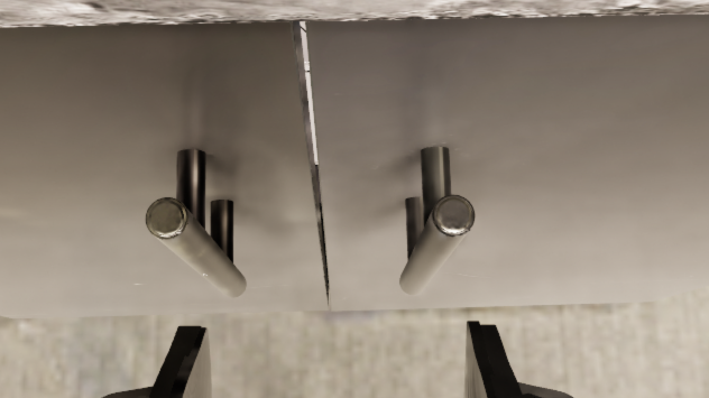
- pixel (140,118) left-right relation to gripper: Left.
- pixel (140,118) up/down from approach axis (gripper frame): 48 mm up.
- tool tip to pixel (518,170): 131 mm.
